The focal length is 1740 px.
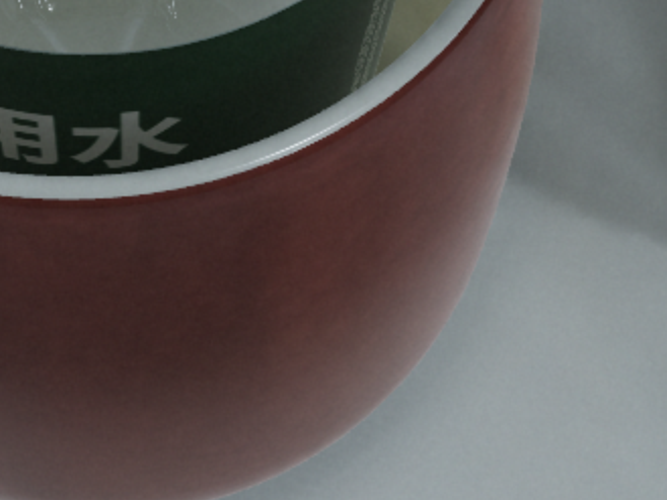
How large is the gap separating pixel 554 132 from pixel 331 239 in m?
0.10

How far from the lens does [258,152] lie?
13.0 cm

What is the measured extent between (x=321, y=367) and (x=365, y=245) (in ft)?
0.07

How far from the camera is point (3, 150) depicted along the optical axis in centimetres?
14.8

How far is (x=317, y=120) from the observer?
0.13 metres

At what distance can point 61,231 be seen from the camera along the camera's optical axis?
131mm

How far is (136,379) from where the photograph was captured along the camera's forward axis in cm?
15.3

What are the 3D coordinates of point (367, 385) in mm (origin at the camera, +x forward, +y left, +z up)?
(181, -4, -14)

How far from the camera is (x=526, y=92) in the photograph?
16.8 centimetres

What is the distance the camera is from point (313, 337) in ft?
0.52

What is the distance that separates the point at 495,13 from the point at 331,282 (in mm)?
27

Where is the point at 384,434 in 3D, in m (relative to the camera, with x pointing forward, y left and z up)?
(0.217, -0.006, -0.023)

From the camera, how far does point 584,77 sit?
0.24 m

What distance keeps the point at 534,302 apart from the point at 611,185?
0.02 metres

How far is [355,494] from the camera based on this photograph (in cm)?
21.4

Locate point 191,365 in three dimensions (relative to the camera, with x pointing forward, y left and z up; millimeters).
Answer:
(153, 12, -10)
